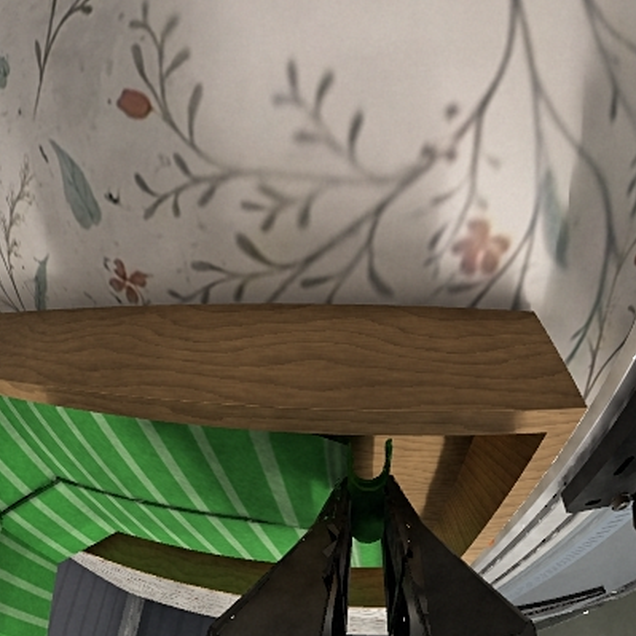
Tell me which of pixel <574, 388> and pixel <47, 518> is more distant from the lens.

Pixel <47, 518>

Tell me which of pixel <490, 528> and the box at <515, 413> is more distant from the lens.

Pixel <490, 528>

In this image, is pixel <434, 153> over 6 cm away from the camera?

Yes

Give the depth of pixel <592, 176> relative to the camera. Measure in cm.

6.8 cm

